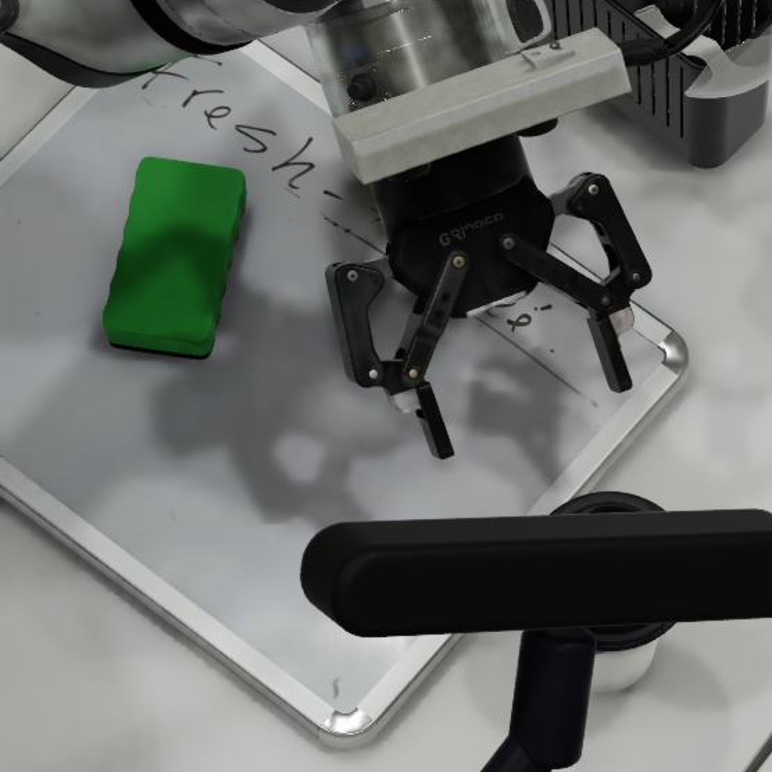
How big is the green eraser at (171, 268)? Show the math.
True size ≈ 10.6 cm
Edge pixels: (152, 353), (195, 162)
Size in the image = sqrt((195 - 152)^2 + (353 - 162)^2) = 196 px
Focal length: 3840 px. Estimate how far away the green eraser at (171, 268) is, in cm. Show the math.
Distance = focal length * true size / size in the image = 3840 * 10.6 / 196 = 207.7 cm
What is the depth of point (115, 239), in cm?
198.8
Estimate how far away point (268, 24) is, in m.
1.707
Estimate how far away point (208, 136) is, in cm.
201.8
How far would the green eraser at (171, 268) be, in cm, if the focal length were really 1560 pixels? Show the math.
Distance = focal length * true size / size in the image = 1560 * 10.6 / 196 = 84.4 cm
